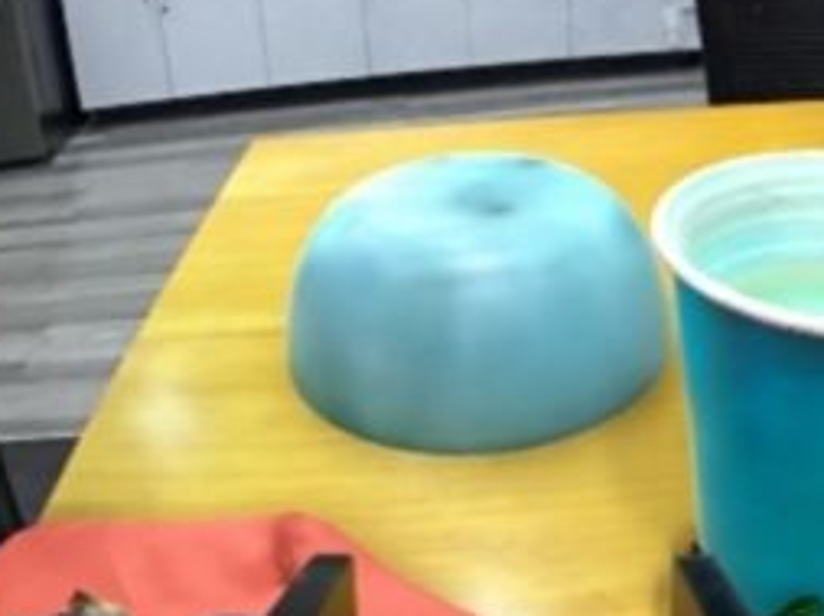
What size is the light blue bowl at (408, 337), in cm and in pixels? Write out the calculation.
Physical size ≈ 15.3 cm
Opposite edges: (286, 304), (670, 304)
Size in the image = 670 - 286 = 384 px
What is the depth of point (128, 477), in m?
0.290
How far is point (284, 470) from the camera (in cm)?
29.7
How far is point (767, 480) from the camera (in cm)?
19.2
